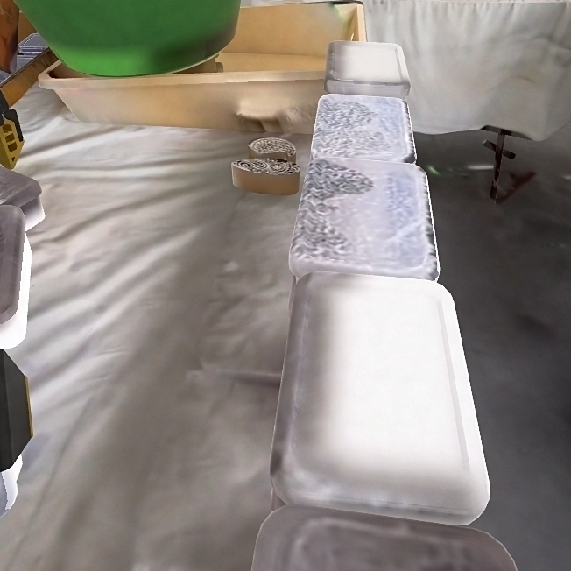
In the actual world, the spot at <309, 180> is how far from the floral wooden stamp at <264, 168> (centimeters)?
22.6 centimetres.
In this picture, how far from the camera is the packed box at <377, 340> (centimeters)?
24.2 centimetres.
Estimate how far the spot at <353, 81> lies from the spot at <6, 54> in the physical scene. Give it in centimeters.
69.8 centimetres.
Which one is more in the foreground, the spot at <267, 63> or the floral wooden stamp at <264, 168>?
The floral wooden stamp at <264, 168>.
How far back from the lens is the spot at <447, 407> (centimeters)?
21.4 centimetres.
